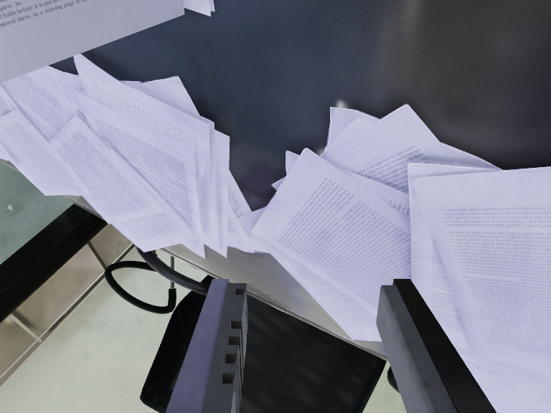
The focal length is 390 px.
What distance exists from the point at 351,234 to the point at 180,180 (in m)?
0.272

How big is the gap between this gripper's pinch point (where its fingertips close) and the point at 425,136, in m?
0.278

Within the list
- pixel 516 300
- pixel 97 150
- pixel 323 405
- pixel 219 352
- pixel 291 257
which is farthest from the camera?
pixel 323 405

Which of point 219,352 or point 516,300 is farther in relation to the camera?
point 516,300

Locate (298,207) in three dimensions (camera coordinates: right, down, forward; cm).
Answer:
(2.9, 0.1, 47.6)

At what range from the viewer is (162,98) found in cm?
47.8

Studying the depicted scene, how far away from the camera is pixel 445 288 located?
0.438m

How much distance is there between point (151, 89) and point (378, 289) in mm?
386

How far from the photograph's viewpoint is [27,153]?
84.9cm

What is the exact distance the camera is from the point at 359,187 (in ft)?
1.317

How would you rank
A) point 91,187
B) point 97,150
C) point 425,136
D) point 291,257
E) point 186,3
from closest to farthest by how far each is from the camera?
point 425,136, point 186,3, point 291,257, point 97,150, point 91,187

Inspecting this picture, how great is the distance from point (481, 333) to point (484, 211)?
0.199 meters

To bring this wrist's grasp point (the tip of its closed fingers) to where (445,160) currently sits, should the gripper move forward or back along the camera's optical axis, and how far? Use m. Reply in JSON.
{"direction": "forward", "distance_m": 0.246}

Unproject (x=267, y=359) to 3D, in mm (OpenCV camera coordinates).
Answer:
(-21, 419, 1063)

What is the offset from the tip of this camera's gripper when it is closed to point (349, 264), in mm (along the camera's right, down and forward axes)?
(89, 55, 425)

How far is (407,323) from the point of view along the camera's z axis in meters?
0.071

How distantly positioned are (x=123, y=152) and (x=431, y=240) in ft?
1.550

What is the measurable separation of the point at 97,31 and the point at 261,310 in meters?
0.890

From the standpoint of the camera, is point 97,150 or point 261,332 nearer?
point 97,150

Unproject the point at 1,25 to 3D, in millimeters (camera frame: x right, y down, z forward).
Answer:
(-185, -122, 262)

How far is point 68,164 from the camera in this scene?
2.530 ft

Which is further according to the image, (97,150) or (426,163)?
(97,150)

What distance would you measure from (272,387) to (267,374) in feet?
0.122

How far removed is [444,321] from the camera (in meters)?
0.481

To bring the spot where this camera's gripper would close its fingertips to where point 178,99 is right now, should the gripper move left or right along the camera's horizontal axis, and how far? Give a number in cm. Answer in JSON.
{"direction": "left", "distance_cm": 12.4}

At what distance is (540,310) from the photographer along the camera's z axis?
0.389 m

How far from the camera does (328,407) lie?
1.034 m
